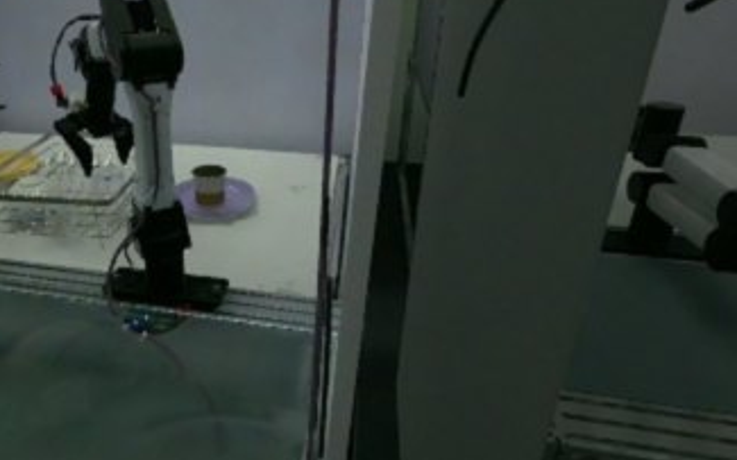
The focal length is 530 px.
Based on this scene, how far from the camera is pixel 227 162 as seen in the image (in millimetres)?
1377

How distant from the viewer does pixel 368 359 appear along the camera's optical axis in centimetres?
217.4

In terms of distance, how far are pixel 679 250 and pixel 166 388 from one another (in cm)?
97.1

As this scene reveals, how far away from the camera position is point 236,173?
1314 mm

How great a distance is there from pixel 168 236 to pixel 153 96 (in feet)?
0.749

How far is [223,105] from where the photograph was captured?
1.453m

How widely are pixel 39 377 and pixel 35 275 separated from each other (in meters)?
0.264

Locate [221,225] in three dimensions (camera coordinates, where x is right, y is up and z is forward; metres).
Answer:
(-0.319, 0.012, 1.065)

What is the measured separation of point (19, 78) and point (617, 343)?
5.346ft

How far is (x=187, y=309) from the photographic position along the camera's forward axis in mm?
798

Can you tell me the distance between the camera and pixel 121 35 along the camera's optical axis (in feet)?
2.031

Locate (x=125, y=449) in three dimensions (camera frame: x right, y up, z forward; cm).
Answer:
(-27.8, -24.4, 57.4)

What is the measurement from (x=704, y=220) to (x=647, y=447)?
38.7 centimetres

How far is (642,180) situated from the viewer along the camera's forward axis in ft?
3.658

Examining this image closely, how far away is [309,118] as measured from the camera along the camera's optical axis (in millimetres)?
1475

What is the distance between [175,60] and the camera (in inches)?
26.27

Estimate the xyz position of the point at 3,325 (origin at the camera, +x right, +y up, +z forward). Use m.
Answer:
(-0.552, -0.145, 0.709)

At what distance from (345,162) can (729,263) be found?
0.893 meters
